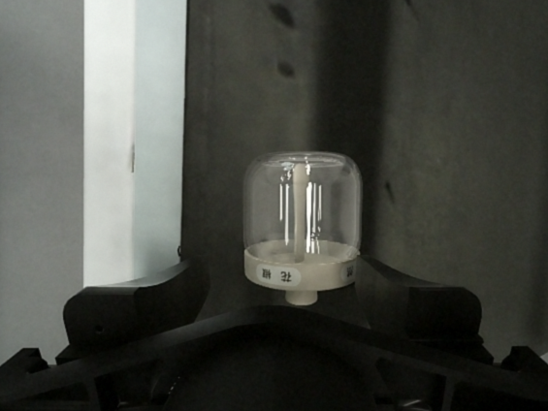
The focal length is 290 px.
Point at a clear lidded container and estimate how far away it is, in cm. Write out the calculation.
Position in the image: (305, 198)
Edges: (302, 150), (302, 290)
Span in pixels = 290 - 150 = 140 px
Real span: about 8.0 cm
Depth = focal length * real span / span in pixels = 290 * 8.0 / 140 = 16.6 cm
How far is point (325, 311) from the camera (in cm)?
26.8
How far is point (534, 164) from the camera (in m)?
0.460
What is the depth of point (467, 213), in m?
0.373
